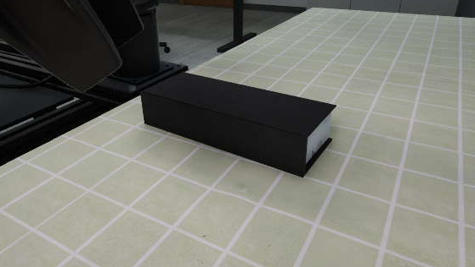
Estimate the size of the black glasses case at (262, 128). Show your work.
True span ~ 17.9 cm
Opposite edges: (141, 102), (329, 143)
Span in pixels = sqrt((329 - 141)**2 + (143 - 102)**2) = 192 px
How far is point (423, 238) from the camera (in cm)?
21.9
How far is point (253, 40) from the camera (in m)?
0.644
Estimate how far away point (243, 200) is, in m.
0.254
